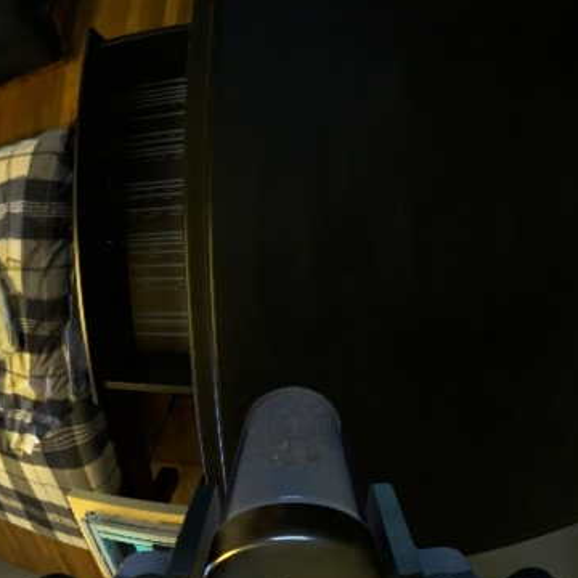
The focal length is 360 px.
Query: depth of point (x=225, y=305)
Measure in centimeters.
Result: Point (x=225, y=305) sits 20.8 centimeters from the camera.
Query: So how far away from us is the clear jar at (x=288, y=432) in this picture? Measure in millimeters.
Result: Relative to the camera, the clear jar at (x=288, y=432) sits at a depth of 109 millimeters.
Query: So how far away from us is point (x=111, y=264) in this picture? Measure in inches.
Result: The camera is separated from point (x=111, y=264) by 21.8 inches.
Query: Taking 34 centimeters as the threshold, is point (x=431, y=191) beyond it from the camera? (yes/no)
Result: no
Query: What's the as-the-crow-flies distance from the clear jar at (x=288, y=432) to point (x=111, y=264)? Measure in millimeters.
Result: A string stretched from the clear jar at (x=288, y=432) to point (x=111, y=264) would measure 543 millimeters.
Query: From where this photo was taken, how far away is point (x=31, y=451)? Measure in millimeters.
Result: The camera sees point (x=31, y=451) at a depth of 878 millimeters.
